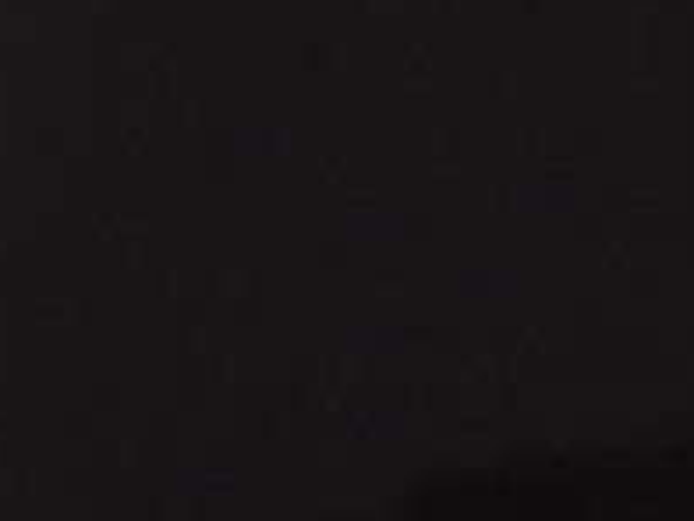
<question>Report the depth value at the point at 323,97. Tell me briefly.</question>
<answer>I'd say 21.0 cm.</answer>
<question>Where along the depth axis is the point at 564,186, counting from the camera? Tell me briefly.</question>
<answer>The camera is 18.1 cm from the point at 564,186.</answer>
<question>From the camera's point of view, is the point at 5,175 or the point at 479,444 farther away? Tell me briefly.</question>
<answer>Farther: the point at 5,175</answer>
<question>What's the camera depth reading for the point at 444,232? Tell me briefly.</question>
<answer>About 19.1 cm.</answer>
